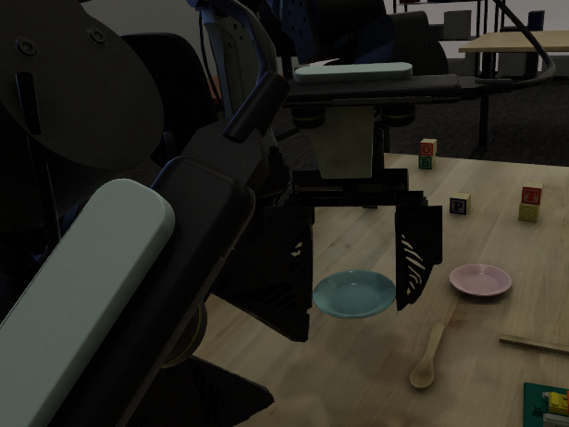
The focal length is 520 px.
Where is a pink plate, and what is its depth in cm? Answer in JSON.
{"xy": [485, 281], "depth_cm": 69.1}
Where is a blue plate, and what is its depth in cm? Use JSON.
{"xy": [357, 297], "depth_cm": 49.4}
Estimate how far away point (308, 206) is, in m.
0.495
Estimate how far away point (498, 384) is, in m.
0.521
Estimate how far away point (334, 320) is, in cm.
63.9
